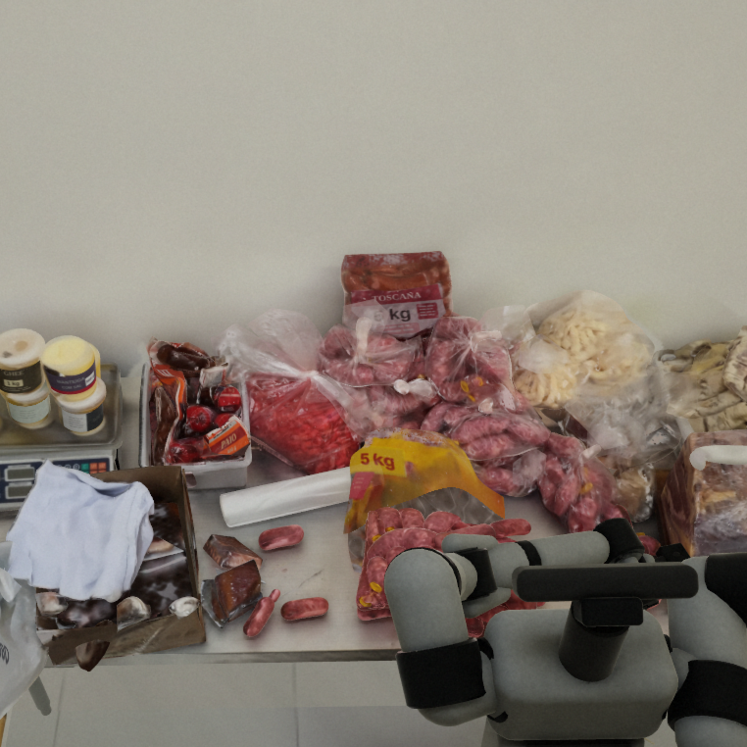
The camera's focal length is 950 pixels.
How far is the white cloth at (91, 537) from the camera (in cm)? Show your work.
Actual size ≈ 23.5 cm
Edges: (15, 518), (146, 551)
Size in the image = √((146 − 15)² + (551 − 518)²) = 135 px
Depth = focal length × actual size / size in the image = 950 × 23.5 / 135 = 165.4 cm
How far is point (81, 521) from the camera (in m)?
1.642
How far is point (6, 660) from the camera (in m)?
1.533
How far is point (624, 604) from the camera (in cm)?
94.9
